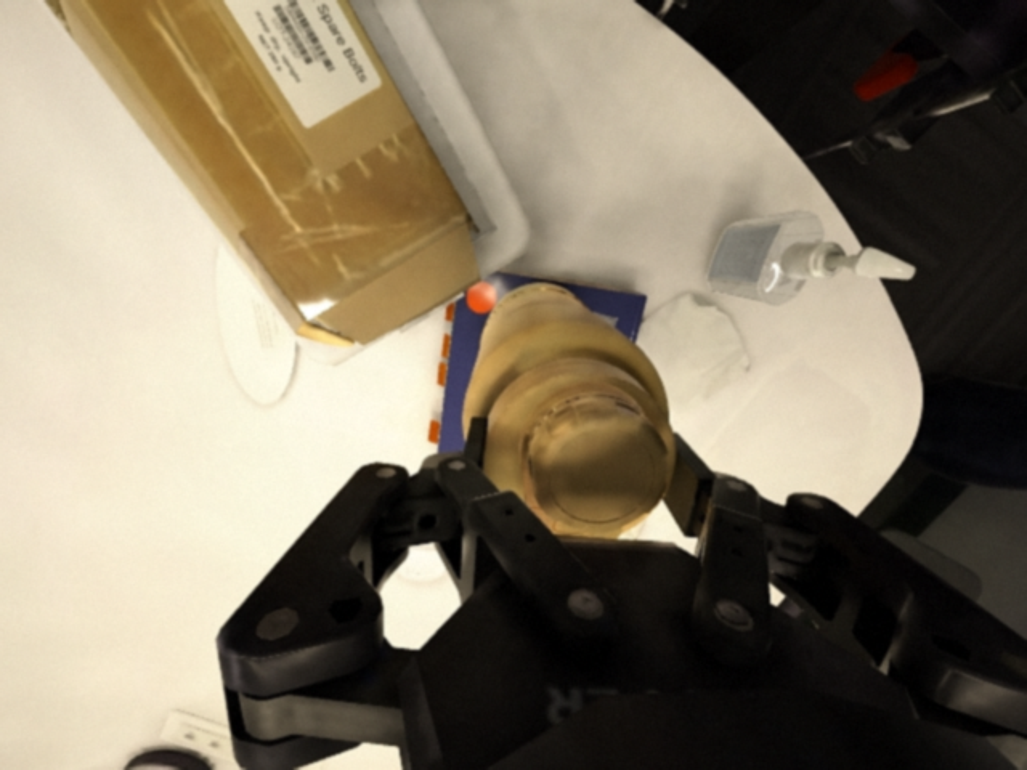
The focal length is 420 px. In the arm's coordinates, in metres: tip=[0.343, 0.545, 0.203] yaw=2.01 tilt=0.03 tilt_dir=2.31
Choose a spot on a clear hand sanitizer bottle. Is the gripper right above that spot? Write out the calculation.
Clear hand sanitizer bottle: at (780, 247)
Spot straight below the gripper: (532, 338)
Gap right in the image ≈ 0.189 m
Gap up in the image ≈ 0.092 m
Image right, in the arm's axes = (cos(yaw), sin(yaw)) = (cos(2.01), sin(2.01)) = (-0.425, 0.905)
Image up, in the arm's axes = (-sin(yaw), cos(yaw)) = (-0.905, -0.425)
Move = gap right * image right + gap up * image up = 0.189 * (-0.425, 0.905) + 0.092 * (-0.905, -0.425) = (-0.164, 0.132) m
Goal = tip + move = (0.343, 0.545) + (-0.164, 0.132) = (0.179, 0.677) m
Distance to move = sqrt((-0.164)^2 + 0.132^2) = 0.211 m
Lined up (within 0.02 m)? 0.211 >= 0.02, so no
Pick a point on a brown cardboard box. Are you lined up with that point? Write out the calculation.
Brown cardboard box: at (278, 124)
Spot straight below the gripper: (532, 338)
Gap right in the image ≈ -0.160 m
Gap up in the image ≈ 0.128 m
Image right, in the arm's axes = (cos(yaw), sin(yaw)) = (cos(2.01), sin(2.01)) = (-0.425, 0.905)
Image up, in the arm's axes = (-sin(yaw), cos(yaw)) = (-0.905, -0.425)
Move = gap right * image right + gap up * image up = -0.160 * (-0.425, 0.905) + 0.128 * (-0.905, -0.425) = (-0.048, -0.199) m
Goal = tip + move = (0.343, 0.545) + (-0.048, -0.199) = (0.295, 0.346) m
Distance to move = sqrt((-0.048)^2 + (-0.199)^2) = 0.205 m
Lined up (within 0.02 m)? 0.205 >= 0.02, so no
